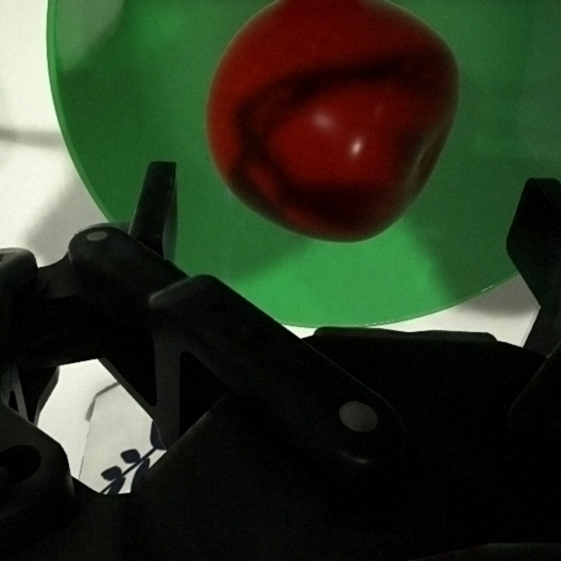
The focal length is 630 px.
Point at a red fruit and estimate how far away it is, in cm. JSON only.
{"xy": [361, 115], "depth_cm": 16.4}
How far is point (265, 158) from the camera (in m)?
0.178
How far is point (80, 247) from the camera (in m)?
0.113
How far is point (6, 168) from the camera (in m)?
0.258
